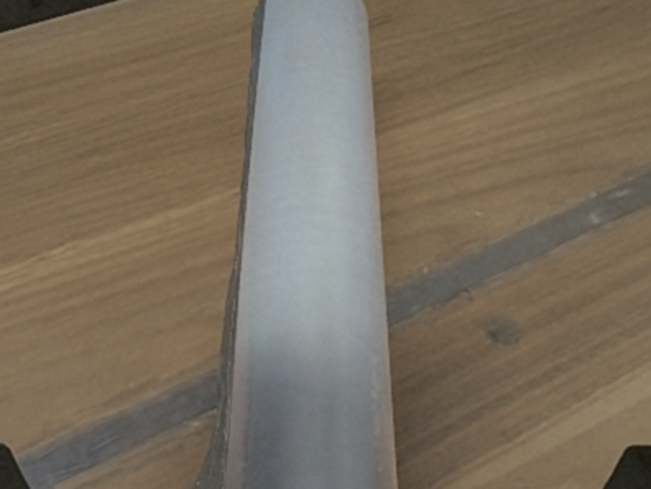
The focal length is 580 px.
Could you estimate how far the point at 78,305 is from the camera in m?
0.264

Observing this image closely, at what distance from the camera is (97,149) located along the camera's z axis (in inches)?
12.30

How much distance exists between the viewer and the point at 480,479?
23.1 centimetres

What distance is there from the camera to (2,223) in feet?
0.937

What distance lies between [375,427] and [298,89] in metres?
0.111

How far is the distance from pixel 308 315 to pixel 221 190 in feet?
0.532

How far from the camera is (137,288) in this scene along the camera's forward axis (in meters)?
0.269

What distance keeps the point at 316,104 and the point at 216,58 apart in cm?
18.4

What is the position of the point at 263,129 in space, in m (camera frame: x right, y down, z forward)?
(-0.020, -0.037, 0.194)

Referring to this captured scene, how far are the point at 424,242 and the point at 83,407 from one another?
6.81 inches

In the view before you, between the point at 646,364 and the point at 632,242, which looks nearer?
the point at 646,364

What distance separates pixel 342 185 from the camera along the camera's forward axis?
17.8cm

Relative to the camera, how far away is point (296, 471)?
134mm

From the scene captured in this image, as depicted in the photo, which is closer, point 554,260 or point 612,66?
point 554,260

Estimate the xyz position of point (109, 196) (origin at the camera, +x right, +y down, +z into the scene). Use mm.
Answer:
(-110, -24, 296)

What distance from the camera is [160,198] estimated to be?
11.69 inches

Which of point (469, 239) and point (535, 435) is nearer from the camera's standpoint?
point (535, 435)

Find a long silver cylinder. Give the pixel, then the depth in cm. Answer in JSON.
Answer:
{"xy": [265, 453], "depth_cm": 13.8}
